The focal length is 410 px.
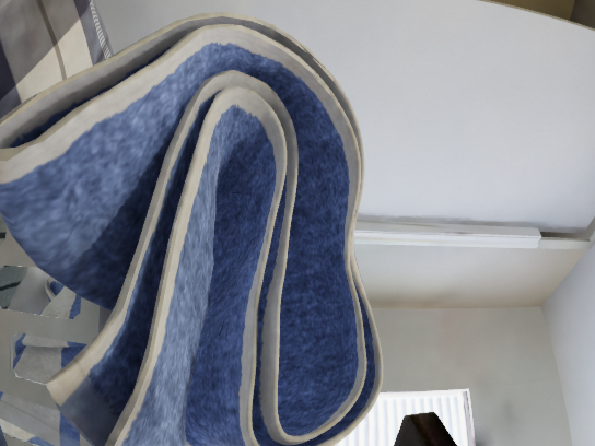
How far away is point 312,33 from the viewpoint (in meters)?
1.05

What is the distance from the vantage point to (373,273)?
5.881 feet

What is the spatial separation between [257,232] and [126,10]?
3.505 ft

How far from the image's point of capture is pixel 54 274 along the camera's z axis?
10.0 cm

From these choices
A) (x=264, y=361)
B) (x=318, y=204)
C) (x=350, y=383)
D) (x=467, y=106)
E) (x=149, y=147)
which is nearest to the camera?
(x=149, y=147)

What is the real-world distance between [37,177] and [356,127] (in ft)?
0.36

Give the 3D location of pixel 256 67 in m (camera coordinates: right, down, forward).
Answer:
(-0.014, -0.057, 0.145)

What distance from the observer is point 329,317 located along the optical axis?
201 mm

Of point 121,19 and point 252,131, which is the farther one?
point 121,19

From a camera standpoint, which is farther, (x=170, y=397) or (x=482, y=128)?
(x=482, y=128)

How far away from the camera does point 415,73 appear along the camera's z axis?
3.751ft

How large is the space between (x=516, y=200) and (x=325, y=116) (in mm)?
1627

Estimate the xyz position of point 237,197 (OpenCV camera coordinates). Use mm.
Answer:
(-28, -12, 191)

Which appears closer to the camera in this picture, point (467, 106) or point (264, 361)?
point (264, 361)

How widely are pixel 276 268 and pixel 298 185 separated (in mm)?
55

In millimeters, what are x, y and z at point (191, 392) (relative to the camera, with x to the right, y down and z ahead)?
(-42, 73, 162)

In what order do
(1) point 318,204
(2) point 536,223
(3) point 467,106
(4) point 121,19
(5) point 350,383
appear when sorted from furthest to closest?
1. (2) point 536,223
2. (3) point 467,106
3. (4) point 121,19
4. (1) point 318,204
5. (5) point 350,383

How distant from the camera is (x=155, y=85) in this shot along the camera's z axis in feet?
0.31

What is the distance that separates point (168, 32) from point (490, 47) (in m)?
1.24

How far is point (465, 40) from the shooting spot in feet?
3.47

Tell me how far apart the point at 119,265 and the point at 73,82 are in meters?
0.06

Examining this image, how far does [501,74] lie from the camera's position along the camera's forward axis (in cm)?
113.1

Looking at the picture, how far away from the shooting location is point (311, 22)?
3.369 ft
